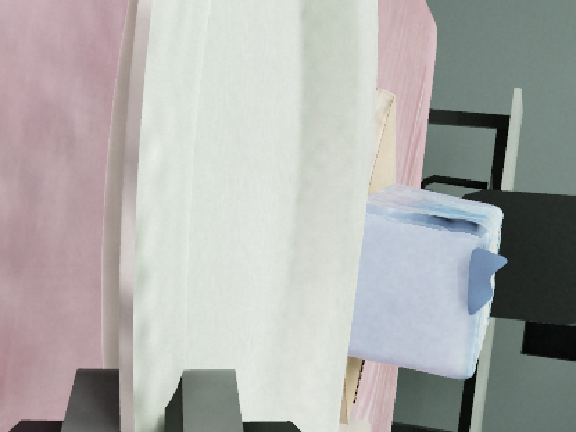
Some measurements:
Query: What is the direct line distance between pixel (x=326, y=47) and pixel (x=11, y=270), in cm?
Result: 10.3 cm.
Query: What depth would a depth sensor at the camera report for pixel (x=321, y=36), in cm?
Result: 23.2 cm.
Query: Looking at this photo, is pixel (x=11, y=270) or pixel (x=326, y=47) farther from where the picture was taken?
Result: Pixel (x=11, y=270).
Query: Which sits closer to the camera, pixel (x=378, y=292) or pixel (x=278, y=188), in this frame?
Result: Pixel (x=278, y=188).
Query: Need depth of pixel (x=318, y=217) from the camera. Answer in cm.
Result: 24.4 cm.
